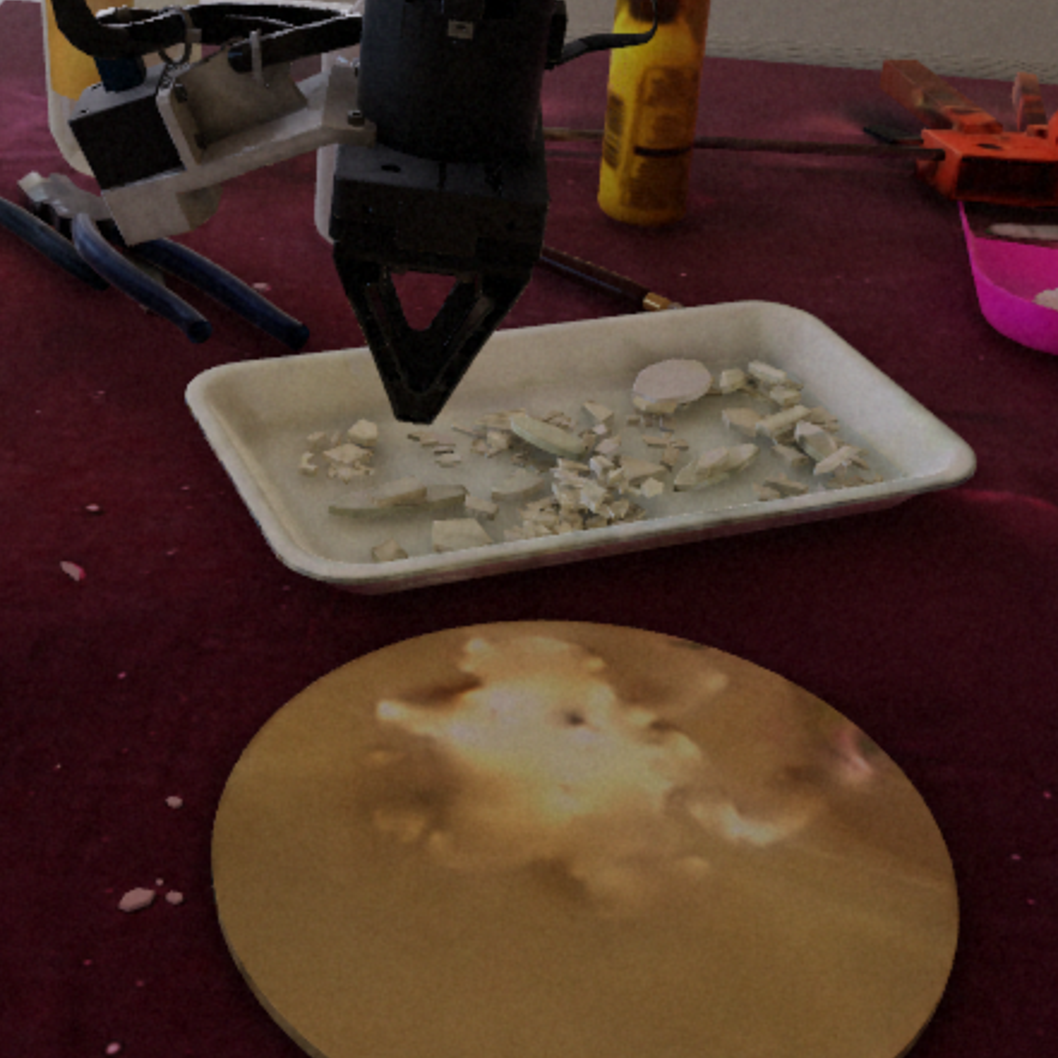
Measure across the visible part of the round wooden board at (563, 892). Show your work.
True span ≈ 20.2 cm
Edge pixels: (214, 892), (957, 892)
Span in the image = 957 − 214 = 743 px
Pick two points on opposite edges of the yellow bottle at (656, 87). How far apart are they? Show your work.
True span ≈ 4.4 cm
Edge pixels: (609, 82), (700, 93)
Span in the image = √((700 − 609)² + (93 − 82)²) = 92 px
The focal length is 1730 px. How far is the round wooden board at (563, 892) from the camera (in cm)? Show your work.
Depth = focal length × true span / span in the image = 1730 × 20.2 / 743 = 47.0 cm
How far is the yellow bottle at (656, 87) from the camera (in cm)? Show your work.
Depth = focal length × true span / span in the image = 1730 × 4.4 / 92 = 82.7 cm
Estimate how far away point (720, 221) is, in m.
0.882
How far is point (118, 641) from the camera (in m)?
0.547
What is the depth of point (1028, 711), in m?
0.561
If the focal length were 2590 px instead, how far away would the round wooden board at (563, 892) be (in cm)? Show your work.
Depth = focal length × true span / span in the image = 2590 × 20.2 / 743 = 70.4 cm
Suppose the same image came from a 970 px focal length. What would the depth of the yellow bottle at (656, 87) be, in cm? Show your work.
Depth = focal length × true span / span in the image = 970 × 4.4 / 92 = 46.4 cm
